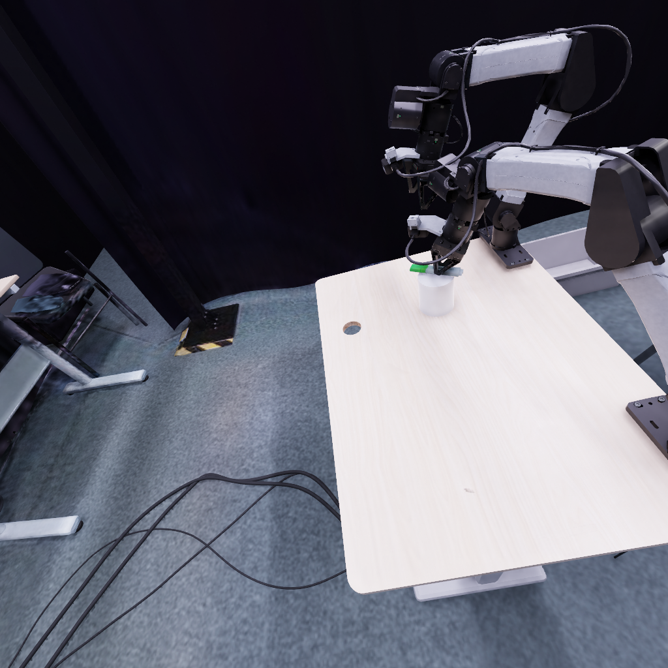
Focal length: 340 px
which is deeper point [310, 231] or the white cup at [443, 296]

point [310, 231]

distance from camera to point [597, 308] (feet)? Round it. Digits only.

5

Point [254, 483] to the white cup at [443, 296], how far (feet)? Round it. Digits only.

3

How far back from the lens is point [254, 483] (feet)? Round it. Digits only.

4

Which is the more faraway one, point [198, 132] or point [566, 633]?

point [198, 132]

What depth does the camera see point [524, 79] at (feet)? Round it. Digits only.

5

